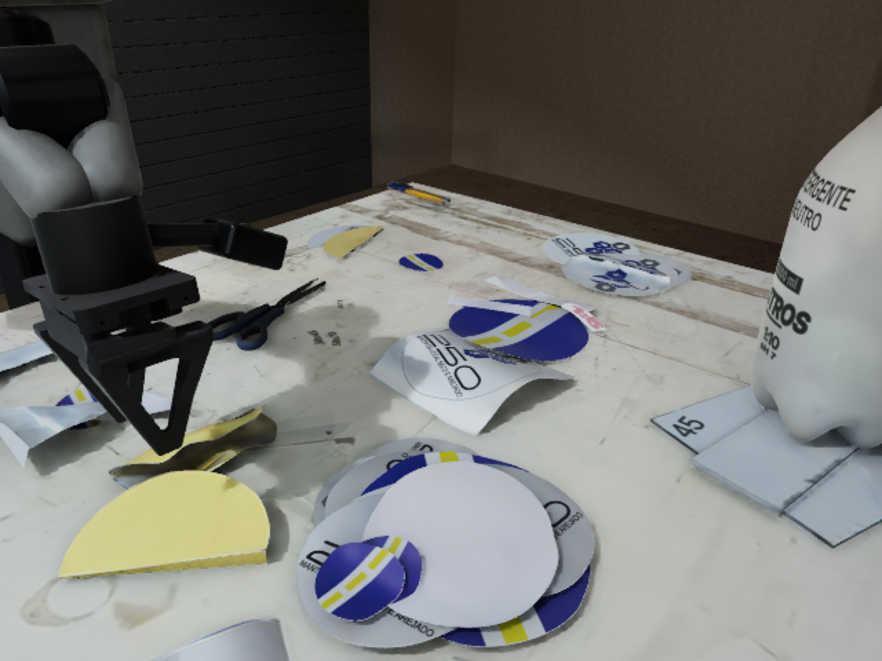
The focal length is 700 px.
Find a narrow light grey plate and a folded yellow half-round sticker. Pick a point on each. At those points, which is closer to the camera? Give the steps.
Narrow light grey plate: at (758, 464), depth ≈ 51.0 cm
Folded yellow half-round sticker: at (135, 518), depth ≈ 43.3 cm
Comparison: 43.3 < 51.0
Answer: folded yellow half-round sticker
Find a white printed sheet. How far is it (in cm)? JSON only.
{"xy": [436, 366], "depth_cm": 59.3}
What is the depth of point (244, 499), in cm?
44.4
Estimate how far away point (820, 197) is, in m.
0.467
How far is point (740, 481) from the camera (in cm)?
49.3
